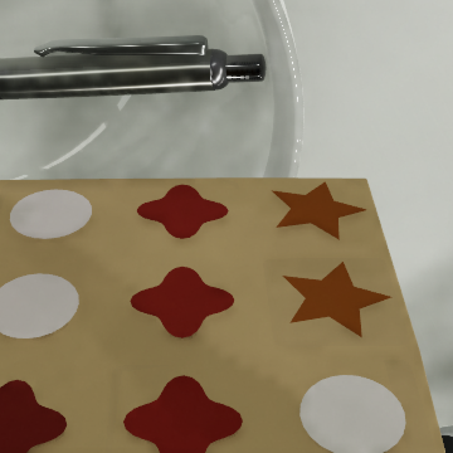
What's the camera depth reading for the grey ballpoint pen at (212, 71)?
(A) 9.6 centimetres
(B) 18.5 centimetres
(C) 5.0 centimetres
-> (B)
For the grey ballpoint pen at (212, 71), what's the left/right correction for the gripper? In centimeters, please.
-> Right: 0.4 centimetres
